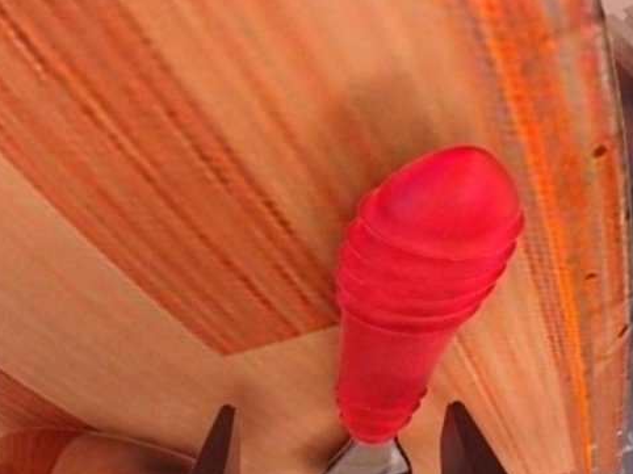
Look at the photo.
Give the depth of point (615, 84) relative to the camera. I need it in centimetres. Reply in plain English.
From the look of it, point (615, 84) is 5.8 centimetres from the camera.

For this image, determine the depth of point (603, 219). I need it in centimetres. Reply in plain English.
The distance between the lens and point (603, 219) is 7.5 centimetres.

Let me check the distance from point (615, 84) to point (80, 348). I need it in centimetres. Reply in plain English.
The vector from point (615, 84) to point (80, 348) has a length of 10.9 centimetres.

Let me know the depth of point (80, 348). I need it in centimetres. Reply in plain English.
Measured from the camera, point (80, 348) is 10.2 centimetres away.

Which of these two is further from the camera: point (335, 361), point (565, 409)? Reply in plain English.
Checking point (335, 361) against point (565, 409), the farther from the camera turns out to be point (565, 409).

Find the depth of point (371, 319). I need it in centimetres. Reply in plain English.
From where the picture was taken, point (371, 319) is about 7.5 centimetres away.

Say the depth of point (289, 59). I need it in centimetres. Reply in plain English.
Relative to the camera, point (289, 59) sits at a depth of 5.7 centimetres.

